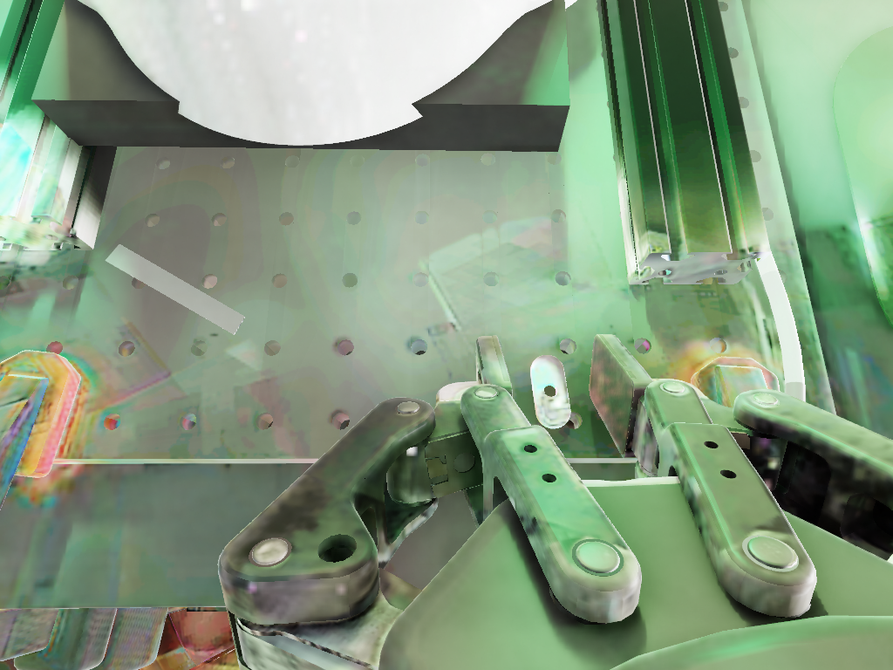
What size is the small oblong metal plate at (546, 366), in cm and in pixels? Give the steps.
Physical size ≈ 2.4 cm
Edge pixels: (545, 355), (555, 428)
Size in the image = √((555 - 545)² + (428 - 355)²) = 74 px
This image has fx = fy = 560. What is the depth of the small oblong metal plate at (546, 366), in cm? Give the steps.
Distance = focal length × physical size / size in the image = 560 × 2.4 / 74 = 18.2 cm
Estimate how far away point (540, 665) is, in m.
0.070
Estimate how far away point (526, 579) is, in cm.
8.3
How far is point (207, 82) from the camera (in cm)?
16.4
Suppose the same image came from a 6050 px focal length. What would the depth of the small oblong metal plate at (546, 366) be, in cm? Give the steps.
Distance = focal length × physical size / size in the image = 6050 × 2.4 / 74 = 196.2 cm
